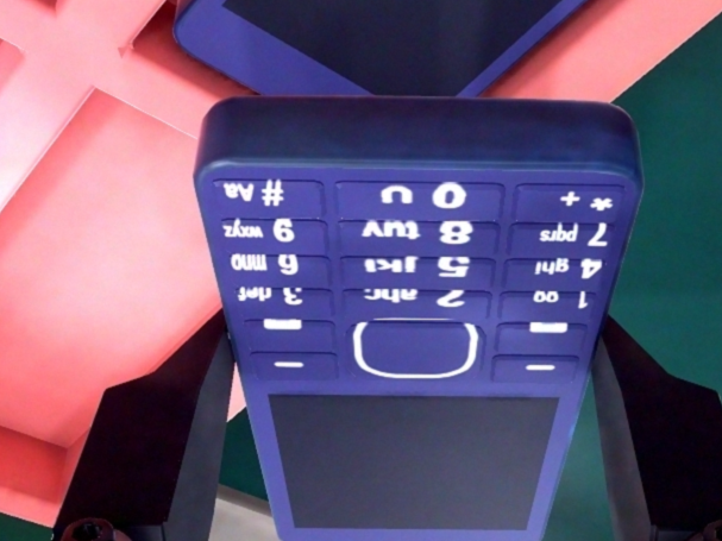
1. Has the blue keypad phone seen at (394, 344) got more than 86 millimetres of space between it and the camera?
yes
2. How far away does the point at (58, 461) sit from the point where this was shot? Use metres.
roughly 0.336 metres
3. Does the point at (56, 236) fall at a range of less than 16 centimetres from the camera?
no
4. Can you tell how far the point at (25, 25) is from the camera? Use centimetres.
roughly 20.8 centimetres
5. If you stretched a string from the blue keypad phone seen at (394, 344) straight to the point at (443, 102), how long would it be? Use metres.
roughly 0.044 metres
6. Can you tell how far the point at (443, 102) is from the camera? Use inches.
roughly 5.6 inches
